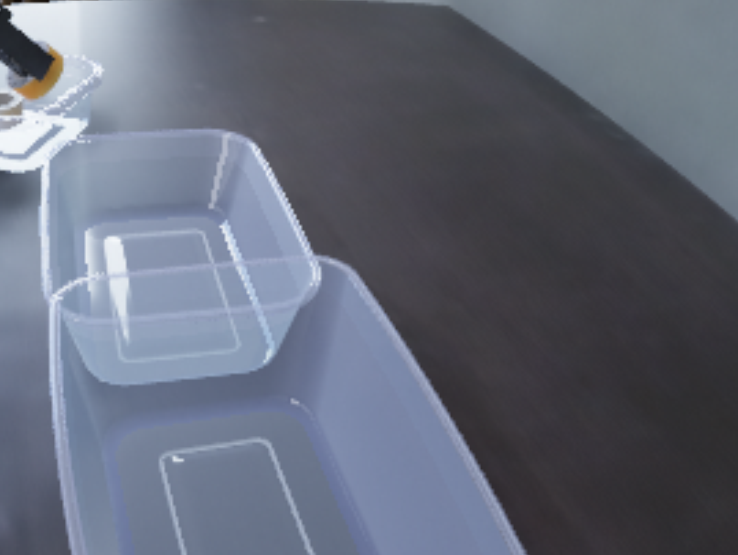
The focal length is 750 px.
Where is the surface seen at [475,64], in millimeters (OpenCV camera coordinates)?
(117, -229, 788)

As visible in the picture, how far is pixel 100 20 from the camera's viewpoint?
743 mm

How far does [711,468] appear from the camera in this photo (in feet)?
1.14

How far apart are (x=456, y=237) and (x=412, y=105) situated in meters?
0.21

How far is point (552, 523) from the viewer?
30.5 centimetres

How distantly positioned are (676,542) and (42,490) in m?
0.27

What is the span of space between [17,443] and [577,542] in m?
0.24

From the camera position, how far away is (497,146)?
613mm

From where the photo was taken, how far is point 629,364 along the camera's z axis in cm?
40.4

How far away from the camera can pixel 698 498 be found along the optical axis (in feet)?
1.08

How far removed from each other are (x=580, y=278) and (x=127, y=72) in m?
0.42

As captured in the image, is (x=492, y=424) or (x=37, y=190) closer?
(x=492, y=424)

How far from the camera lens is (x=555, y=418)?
1.176 feet

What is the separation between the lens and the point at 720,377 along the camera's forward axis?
0.41 meters

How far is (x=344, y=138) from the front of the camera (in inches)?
22.66

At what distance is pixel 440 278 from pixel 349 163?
0.14 metres

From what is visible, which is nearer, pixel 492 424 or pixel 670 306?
pixel 492 424

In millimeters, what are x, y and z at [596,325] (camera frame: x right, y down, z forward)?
(134, 27, 429)

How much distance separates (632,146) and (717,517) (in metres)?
0.43

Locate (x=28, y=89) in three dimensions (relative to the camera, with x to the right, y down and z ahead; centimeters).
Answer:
(-23.2, -13.2, 47.2)
